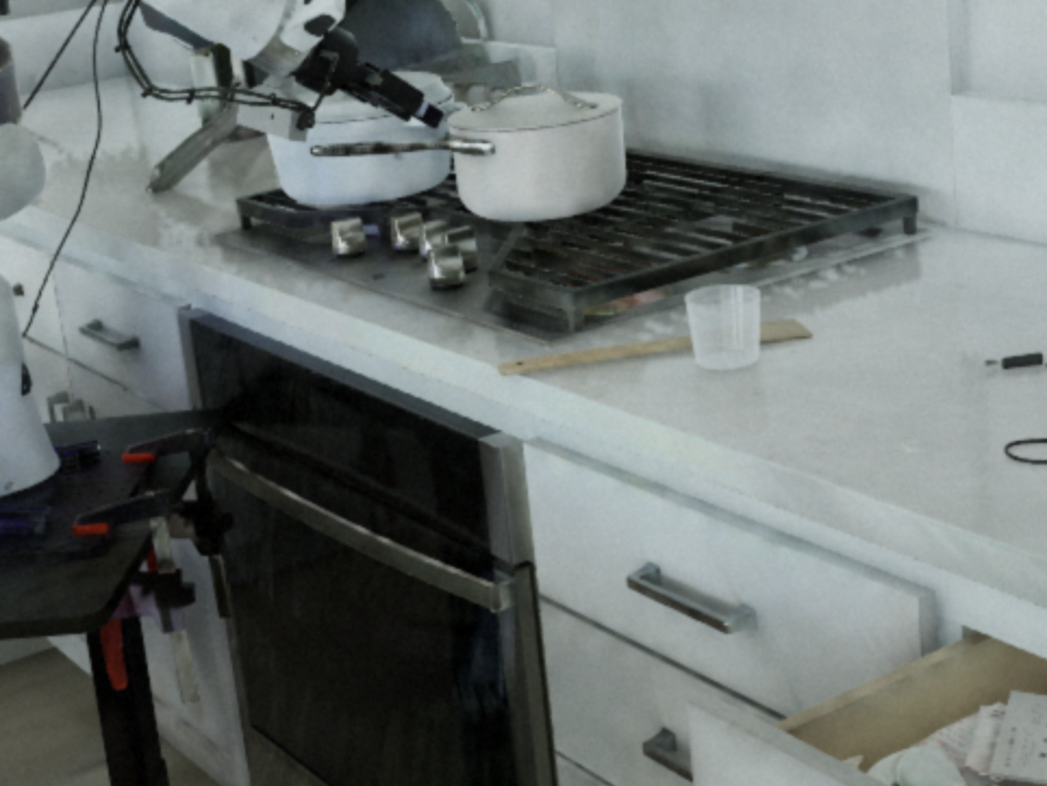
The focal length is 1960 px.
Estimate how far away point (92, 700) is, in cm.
340.8
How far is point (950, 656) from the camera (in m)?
1.430
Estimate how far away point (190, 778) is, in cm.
310.1
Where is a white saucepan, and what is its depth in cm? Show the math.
Pixel: (511, 189)
Edge pixels: (465, 128), (474, 212)
Span in pixels = √((474 − 465)² + (212 − 128)²) = 84 px
True span ≈ 9.9 cm
Distance = focal length × true span ÷ span in pixels = 1960 × 9.9 ÷ 84 = 231.0 cm
